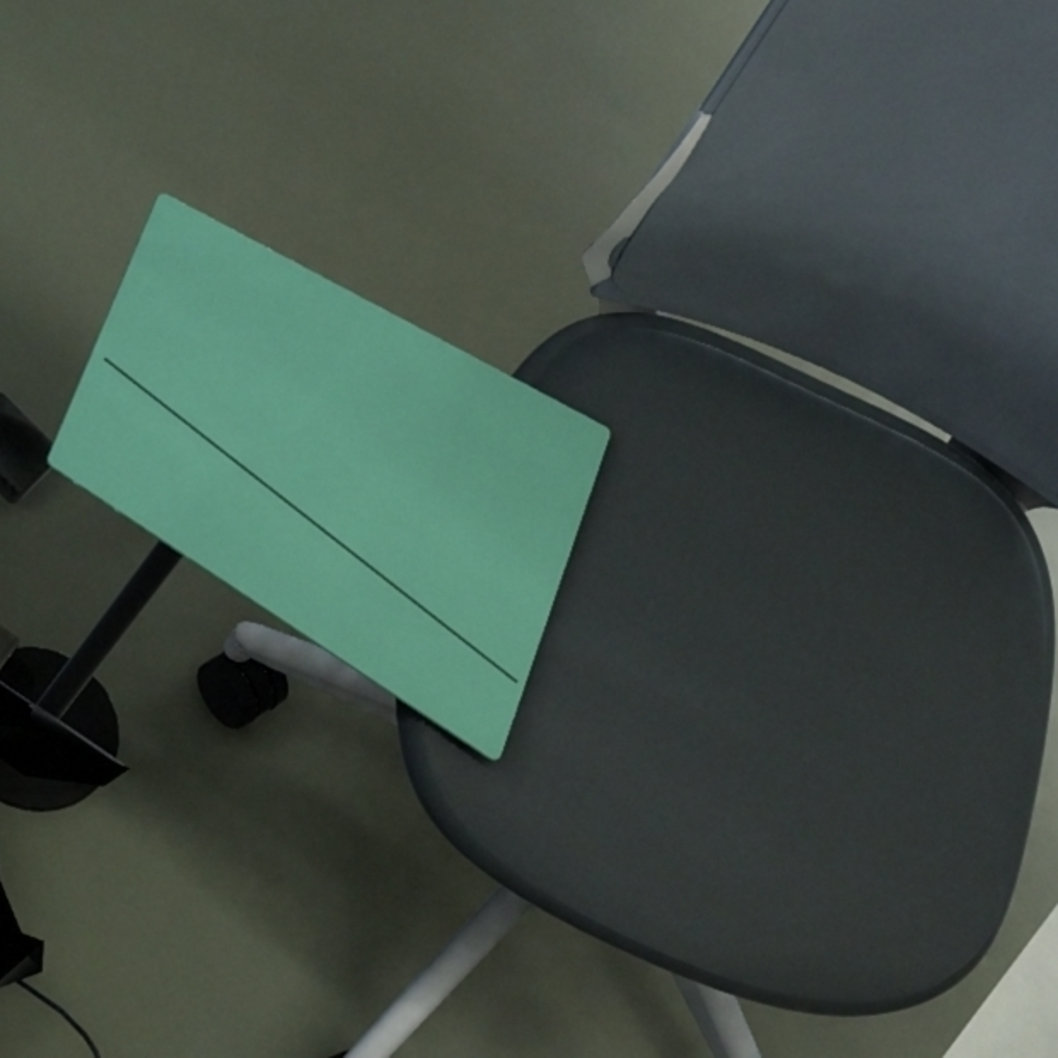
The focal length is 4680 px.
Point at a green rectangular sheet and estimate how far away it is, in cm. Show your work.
Pixel: (417, 557)
Endpoints: (92, 351), (554, 596)
Size in the image = sqrt((554 - 92)^2 + (596 - 351)^2) = 523 px
Real size ≈ 37.2 cm
Distance = focal length * real size / size in the image = 4680 * 37.2 / 523 = 332.9 cm
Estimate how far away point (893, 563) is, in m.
3.462
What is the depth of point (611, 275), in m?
3.405
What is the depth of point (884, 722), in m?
3.402
